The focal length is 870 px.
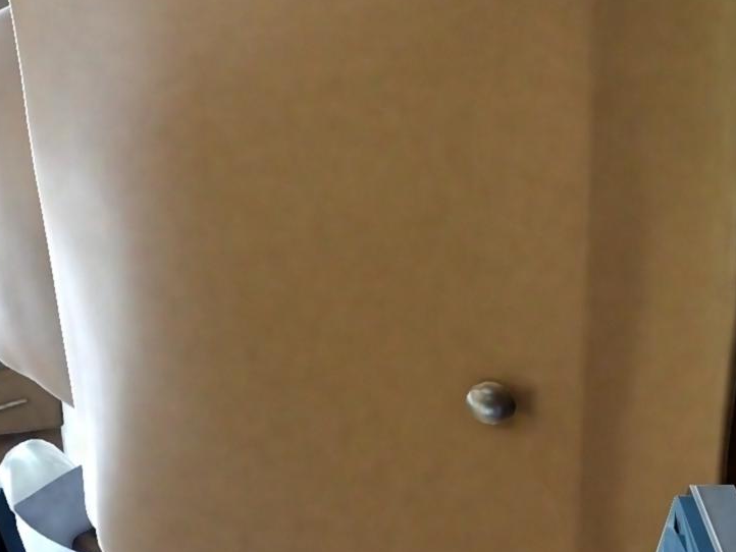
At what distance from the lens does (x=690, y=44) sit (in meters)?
0.154

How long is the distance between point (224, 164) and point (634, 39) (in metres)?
0.114

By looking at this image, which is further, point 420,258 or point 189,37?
point 189,37

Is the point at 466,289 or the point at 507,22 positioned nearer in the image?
the point at 507,22

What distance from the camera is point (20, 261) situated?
1.896 feet

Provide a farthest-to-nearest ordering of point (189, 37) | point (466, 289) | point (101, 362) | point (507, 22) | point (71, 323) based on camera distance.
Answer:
1. point (71, 323)
2. point (101, 362)
3. point (189, 37)
4. point (466, 289)
5. point (507, 22)

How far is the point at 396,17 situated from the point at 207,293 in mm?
100

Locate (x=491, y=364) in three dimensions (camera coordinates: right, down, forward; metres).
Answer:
(0.028, 0.020, 0.196)

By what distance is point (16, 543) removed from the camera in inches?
4.60

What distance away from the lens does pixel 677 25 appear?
0.155 meters

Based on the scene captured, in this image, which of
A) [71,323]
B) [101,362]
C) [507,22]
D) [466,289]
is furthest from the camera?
[71,323]

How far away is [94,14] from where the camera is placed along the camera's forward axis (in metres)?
0.290

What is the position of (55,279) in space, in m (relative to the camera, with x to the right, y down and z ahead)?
(-0.132, 0.002, 0.366)

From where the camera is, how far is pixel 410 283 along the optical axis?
0.665ft

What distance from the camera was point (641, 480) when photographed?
0.181 metres

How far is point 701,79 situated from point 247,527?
0.609 feet

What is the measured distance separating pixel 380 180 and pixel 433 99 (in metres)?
0.024

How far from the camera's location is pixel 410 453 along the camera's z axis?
21.6cm

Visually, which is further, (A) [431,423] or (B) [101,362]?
(B) [101,362]

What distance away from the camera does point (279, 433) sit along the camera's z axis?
0.805ft

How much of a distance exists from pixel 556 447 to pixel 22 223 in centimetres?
46.5

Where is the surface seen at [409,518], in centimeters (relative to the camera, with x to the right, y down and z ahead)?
(1.1, 6.2, 22.0)

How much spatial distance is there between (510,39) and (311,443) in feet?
0.398
